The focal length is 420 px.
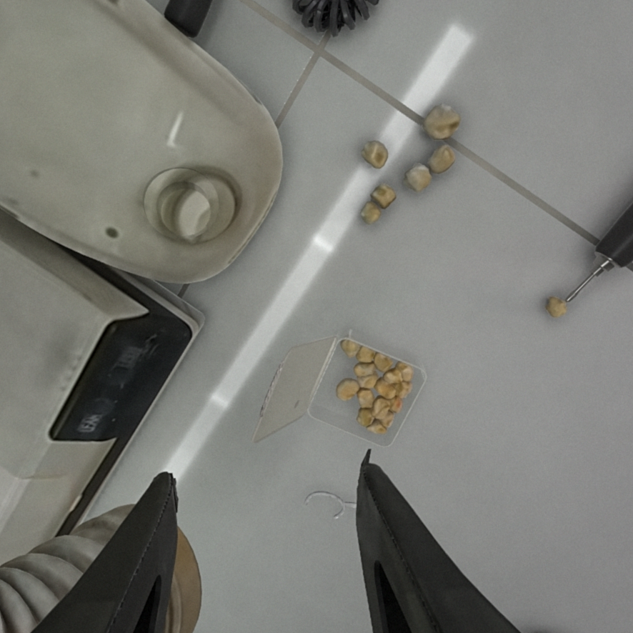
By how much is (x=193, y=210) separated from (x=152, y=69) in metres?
0.052

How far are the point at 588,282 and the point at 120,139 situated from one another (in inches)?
8.87

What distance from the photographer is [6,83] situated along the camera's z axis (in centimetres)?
14.6

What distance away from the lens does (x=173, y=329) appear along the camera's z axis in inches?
8.49

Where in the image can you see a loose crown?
(372, 155)

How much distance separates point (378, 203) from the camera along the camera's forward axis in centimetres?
22.2

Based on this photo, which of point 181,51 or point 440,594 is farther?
point 181,51

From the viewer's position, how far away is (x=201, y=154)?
0.555ft

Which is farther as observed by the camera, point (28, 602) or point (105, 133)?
point (105, 133)

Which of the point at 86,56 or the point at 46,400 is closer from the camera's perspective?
the point at 86,56

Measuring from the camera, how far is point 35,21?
0.142 metres

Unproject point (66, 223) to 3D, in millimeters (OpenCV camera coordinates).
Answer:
(-105, -39, 173)

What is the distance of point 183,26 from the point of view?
0.190 meters

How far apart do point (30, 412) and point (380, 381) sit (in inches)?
7.19

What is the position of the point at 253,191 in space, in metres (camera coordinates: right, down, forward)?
(-0.029, -0.058, 0.193)

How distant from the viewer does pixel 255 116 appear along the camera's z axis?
185 millimetres

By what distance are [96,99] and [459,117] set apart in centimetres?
16.0

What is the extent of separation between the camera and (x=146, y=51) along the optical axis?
15.2 cm
